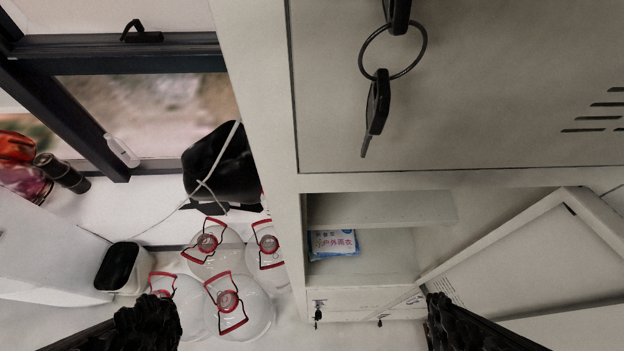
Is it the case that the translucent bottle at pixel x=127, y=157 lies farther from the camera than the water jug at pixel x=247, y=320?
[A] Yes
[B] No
A
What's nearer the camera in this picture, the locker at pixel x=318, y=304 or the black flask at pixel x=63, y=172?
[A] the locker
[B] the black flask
A
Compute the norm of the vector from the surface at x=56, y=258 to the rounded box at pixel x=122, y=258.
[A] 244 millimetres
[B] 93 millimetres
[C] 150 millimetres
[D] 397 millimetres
D
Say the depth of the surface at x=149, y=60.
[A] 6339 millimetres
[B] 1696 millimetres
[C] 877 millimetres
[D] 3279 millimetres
C
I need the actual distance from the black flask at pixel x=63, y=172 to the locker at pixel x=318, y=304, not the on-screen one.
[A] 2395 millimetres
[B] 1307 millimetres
B
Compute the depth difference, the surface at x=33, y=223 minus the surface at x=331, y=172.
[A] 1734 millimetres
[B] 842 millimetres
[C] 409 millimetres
B
